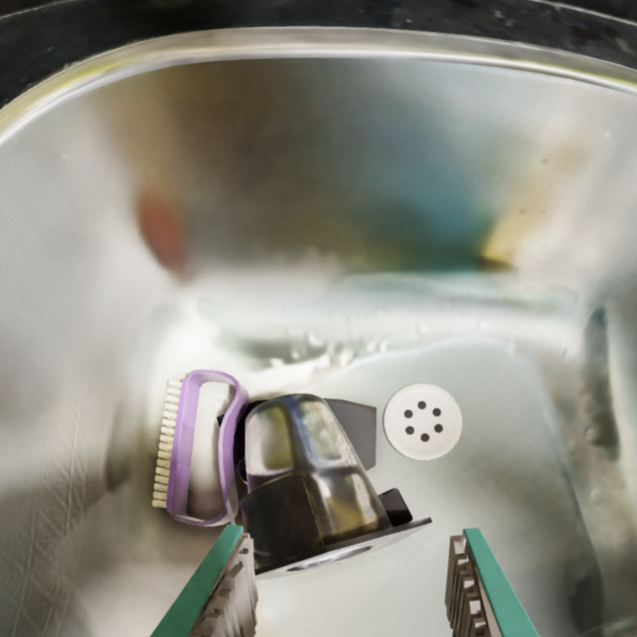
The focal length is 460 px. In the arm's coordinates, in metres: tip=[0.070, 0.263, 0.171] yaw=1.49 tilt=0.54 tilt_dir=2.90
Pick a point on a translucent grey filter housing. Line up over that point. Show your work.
Translucent grey filter housing: at (298, 494)
Going straight down, the gripper lands at: (340, 545)
Error right in the picture: about -0.020 m
Error up in the picture: about 0.022 m
Picture right, in the arm's axes = (cos(yaw), sin(yaw)) = (cos(1.49), sin(1.49)) = (0.081, 0.997)
Picture up, in the arm's axes = (-sin(yaw), cos(yaw)) = (-0.997, 0.081)
Move = error right * picture right + error up * picture up = -0.020 * (0.081, 0.997) + 0.022 * (-0.997, 0.081) = (-0.024, -0.018) m
Target = tip + move = (0.070, 0.263) + (-0.024, -0.018) = (0.046, 0.245) m
Distance to move = sqrt((-0.024)^2 + (-0.018)^2) = 0.030 m
Lined up already (within 0.02 m)? 0.030 >= 0.02, so no
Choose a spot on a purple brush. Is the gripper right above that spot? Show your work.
Purple brush: at (179, 450)
Going straight down, the gripper lands at: (340, 545)
Error right in the picture: about -0.097 m
Error up in the picture: about 0.045 m
Picture right, in the arm's axes = (cos(yaw), sin(yaw)) = (cos(1.49), sin(1.49)) = (0.081, 0.997)
Picture up, in the arm's axes = (-sin(yaw), cos(yaw)) = (-0.997, 0.081)
Move = error right * picture right + error up * picture up = -0.097 * (0.081, 0.997) + 0.045 * (-0.997, 0.081) = (-0.053, -0.093) m
Target = tip + move = (0.070, 0.263) + (-0.053, -0.093) = (0.017, 0.170) m
Distance to move = sqrt((-0.053)^2 + (-0.093)^2) = 0.107 m
Lined up (within 0.02 m)? 0.107 >= 0.02, so no
